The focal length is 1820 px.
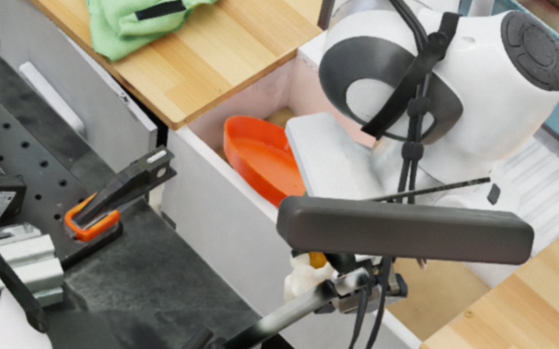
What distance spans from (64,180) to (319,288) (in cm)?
33.1

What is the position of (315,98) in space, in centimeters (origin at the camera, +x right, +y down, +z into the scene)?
(3.6, -7.7, 185.0)

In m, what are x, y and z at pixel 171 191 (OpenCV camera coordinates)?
(-0.108, 0.018, 1.827)

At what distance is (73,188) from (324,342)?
0.359 meters

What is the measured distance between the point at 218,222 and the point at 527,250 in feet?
1.953

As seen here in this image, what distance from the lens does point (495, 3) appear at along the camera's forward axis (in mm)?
1686

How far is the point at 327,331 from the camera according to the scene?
1.727m

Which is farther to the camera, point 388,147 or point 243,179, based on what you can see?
point 243,179

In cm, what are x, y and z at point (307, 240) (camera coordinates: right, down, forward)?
(1.8, 4.3, 118.5)

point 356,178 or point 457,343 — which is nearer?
point 356,178

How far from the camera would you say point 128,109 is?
69.87 inches

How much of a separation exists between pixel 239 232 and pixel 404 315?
0.178 metres

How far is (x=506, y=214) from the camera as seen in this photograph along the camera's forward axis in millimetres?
1246

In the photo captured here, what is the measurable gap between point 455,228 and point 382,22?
8.13 inches

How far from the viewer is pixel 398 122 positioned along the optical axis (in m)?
1.370

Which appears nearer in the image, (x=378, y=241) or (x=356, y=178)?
(x=378, y=241)

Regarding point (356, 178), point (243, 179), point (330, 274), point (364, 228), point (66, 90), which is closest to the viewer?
point (364, 228)

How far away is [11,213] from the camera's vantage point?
57.33 inches

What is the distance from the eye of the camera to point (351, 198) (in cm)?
143.1

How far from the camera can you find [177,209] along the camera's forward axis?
1837 mm

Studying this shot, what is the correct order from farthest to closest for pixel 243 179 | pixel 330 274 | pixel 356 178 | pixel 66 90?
pixel 66 90, pixel 243 179, pixel 330 274, pixel 356 178

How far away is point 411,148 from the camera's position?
1.334m

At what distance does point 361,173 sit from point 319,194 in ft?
0.145
